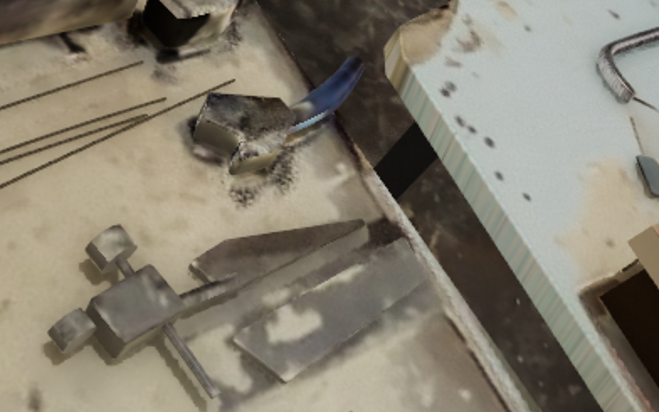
Camera-to-flat steel bar at (295,335) range?
A. 318 mm B. 153 mm C. 662 mm
Answer: A.
Camera-to-surface at (284,246) range?
A. 724 mm B. 3363 mm C. 336 mm D. 1560 mm
Answer: C.
Camera-to-surface at (315,106) range?
A. 373 mm B. 1034 mm C. 621 mm D. 224 mm
Answer: A.
Camera-to-surface at (303,313) range?
A. 231 mm B. 325 mm C. 455 mm
Answer: B.
Camera-to-surface at (105,19) range?
A. 357 mm B. 230 mm
Answer: A.
Camera-to-surface at (4,0) range?
A. 557 mm B. 1003 mm C. 309 mm
Answer: C.
What's the distance to the surface at (47,17) from the camera position?
A. 206 mm B. 127 mm C. 78 mm D. 333 mm
Answer: D.
Does the gap between the lens and the surface at (247,332) exceed 130 mm?
A. No B. Yes
Answer: B.
